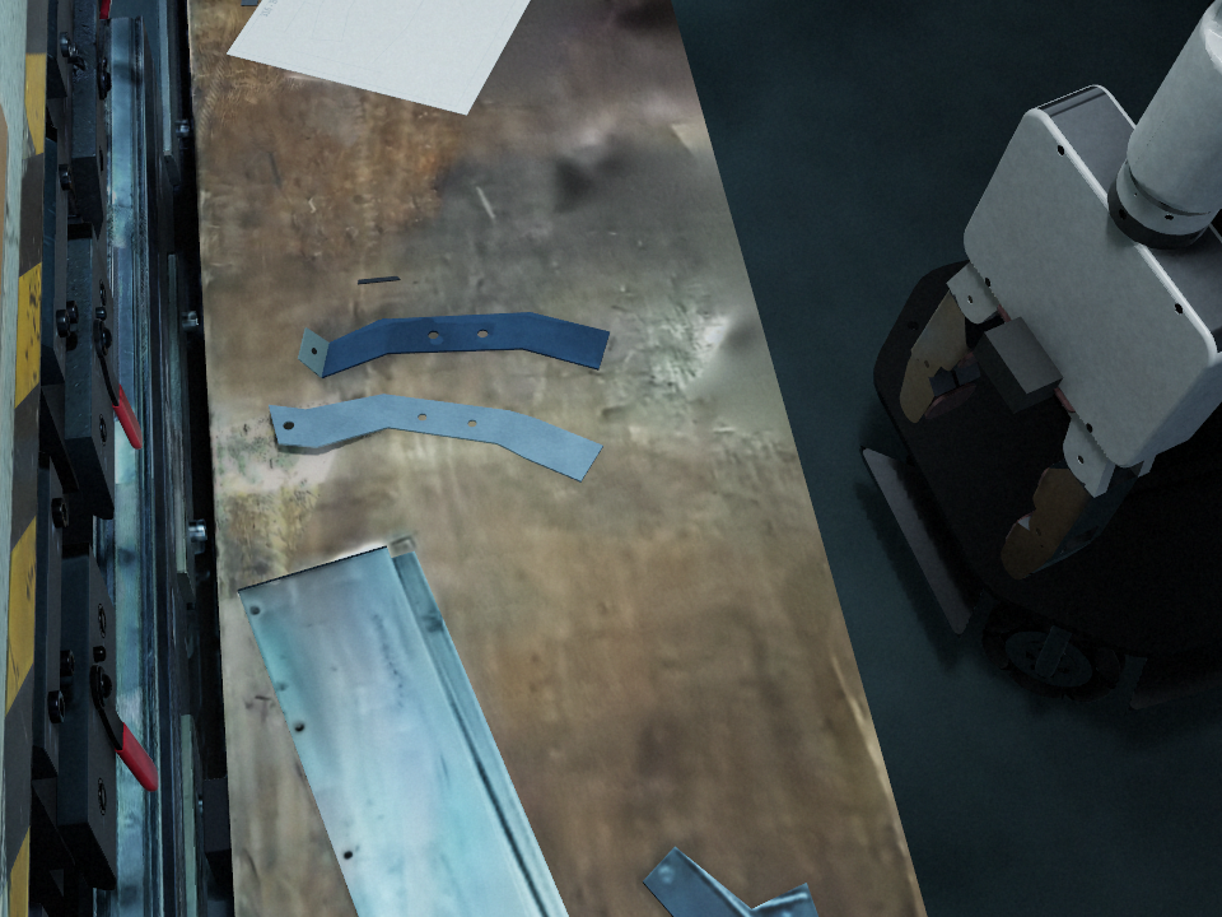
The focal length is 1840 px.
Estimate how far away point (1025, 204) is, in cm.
92.0
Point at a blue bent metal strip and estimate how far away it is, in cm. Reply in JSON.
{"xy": [378, 335], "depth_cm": 135.3}
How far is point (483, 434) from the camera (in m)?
1.297
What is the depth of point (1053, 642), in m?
1.856
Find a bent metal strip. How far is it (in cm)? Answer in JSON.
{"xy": [315, 420], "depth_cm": 129.6}
